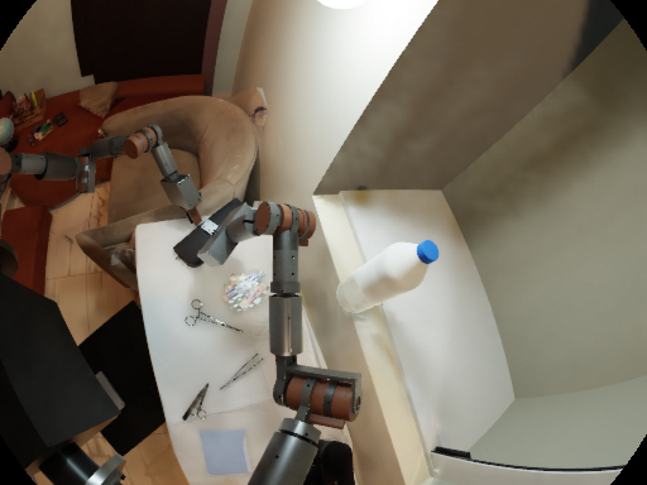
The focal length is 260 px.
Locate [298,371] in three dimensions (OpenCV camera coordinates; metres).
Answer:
(-0.041, 0.215, 0.392)

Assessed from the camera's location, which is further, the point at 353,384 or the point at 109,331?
the point at 109,331

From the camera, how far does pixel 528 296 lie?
0.55 m

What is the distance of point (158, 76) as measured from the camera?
1256 mm

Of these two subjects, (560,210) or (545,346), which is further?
(545,346)

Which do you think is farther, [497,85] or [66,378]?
[497,85]

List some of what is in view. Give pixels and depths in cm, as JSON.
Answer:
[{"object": "white bottle", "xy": [386, 269], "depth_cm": 36.8}, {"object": "beige cushion", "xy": [100, 99], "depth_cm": 95.3}, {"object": "blue cloth", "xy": [217, 445], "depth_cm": 49.5}]

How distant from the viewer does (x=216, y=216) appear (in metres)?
0.75

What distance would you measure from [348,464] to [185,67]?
2.17m

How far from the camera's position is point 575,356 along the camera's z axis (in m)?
0.40

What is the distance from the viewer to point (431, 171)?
2.163 ft

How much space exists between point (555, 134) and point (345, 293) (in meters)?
0.65

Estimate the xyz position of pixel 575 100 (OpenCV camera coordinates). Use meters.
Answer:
(0.609, -0.343, 0.341)

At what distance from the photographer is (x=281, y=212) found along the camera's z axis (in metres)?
0.43

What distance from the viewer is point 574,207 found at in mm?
414

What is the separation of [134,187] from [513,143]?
150.6cm

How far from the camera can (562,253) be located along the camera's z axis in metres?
0.46

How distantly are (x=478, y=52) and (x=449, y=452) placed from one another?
0.77 m
